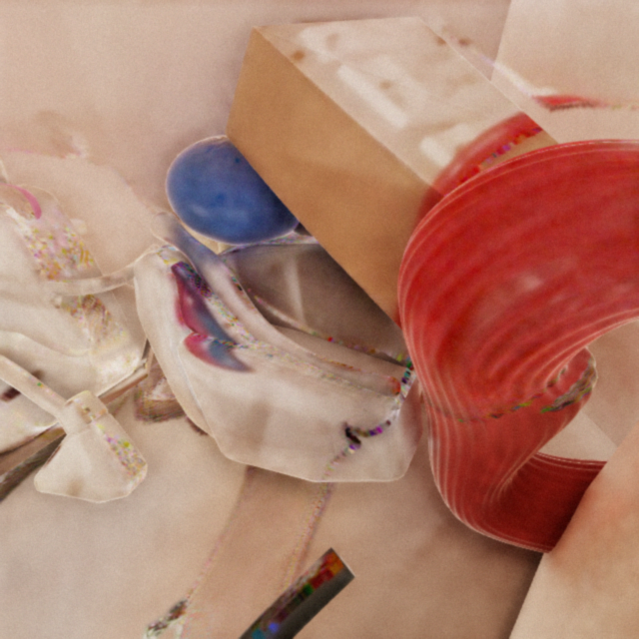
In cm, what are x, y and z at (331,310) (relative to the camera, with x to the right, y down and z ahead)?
(0.6, -0.4, 20.5)

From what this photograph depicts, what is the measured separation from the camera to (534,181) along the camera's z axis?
0.351ft

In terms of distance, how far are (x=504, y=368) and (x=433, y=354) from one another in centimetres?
1.9

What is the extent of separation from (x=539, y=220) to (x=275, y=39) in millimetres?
153

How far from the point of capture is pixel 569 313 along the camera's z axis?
0.345 ft

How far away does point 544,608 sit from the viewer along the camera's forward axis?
136 millimetres

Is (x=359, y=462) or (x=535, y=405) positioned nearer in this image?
(x=535, y=405)

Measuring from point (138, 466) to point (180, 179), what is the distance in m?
0.136

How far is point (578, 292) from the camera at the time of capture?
103mm

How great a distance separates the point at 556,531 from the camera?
0.173 meters

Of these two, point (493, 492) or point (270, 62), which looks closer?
point (493, 492)

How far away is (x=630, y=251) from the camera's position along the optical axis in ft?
0.333

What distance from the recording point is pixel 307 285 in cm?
21.0

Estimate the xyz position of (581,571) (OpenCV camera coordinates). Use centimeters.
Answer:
(7.0, 6.7, 11.8)

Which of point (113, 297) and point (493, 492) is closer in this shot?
point (493, 492)

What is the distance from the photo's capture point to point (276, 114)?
19.4 centimetres

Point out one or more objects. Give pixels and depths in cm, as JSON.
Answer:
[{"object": "red coil", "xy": [524, 239], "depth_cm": 10.3}]

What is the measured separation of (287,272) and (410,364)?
0.242 feet
